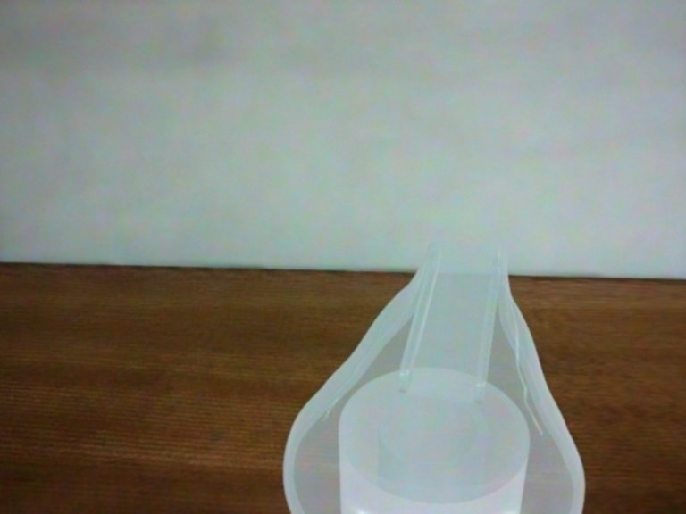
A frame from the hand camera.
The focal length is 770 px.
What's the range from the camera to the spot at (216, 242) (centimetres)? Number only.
42.3

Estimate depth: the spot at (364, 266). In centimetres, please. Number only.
42.4

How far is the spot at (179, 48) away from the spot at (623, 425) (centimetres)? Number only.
26.2

